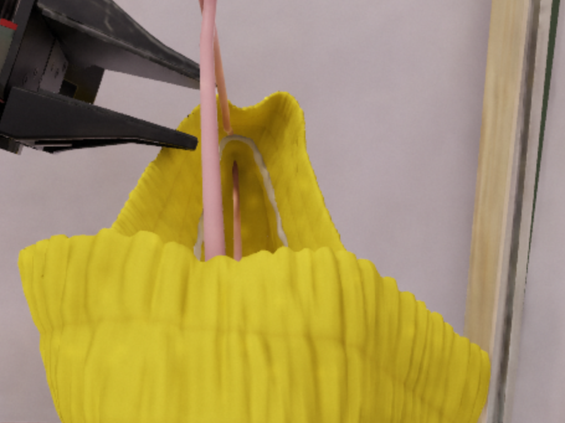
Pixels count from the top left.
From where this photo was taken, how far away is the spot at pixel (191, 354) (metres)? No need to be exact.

Estimated at 0.10 metres.

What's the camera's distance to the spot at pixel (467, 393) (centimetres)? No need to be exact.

It's roughly 13 centimetres from the lens.

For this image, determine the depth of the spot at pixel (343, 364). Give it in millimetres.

101 millimetres from the camera.

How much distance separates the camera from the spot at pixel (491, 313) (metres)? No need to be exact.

That's 0.54 metres.

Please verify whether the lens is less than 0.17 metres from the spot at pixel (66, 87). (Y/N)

N

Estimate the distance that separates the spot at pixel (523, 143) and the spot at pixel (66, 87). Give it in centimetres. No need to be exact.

About 41 centimetres, straight-line.

